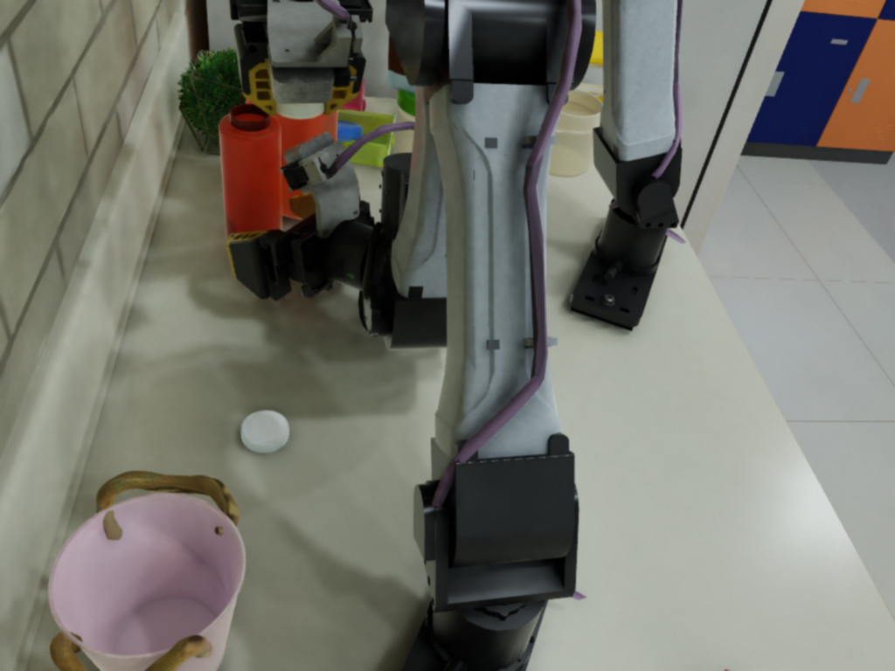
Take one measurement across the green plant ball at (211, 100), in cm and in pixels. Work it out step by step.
Actual span: about 11.4 cm
Edge pixels: (207, 50), (217, 155)
Span in pixels = sqrt((217 - 207)^2 + (155 - 50)^2) = 105 px
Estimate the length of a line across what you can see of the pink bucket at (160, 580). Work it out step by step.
Actual span: about 10.1 cm
Edge pixels: (51, 570), (245, 570)
Span in pixels = 245 - 51 = 194 px
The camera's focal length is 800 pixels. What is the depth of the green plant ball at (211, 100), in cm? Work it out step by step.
Distance from the camera = focal length * actual span / span in pixels = 800 * 11.4 / 105 = 86.9 cm
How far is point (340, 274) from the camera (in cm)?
70.5
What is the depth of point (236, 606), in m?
0.524
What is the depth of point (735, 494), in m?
0.650
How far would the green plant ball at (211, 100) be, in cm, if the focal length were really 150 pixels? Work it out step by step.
Distance from the camera = focal length * actual span / span in pixels = 150 * 11.4 / 105 = 16.3 cm
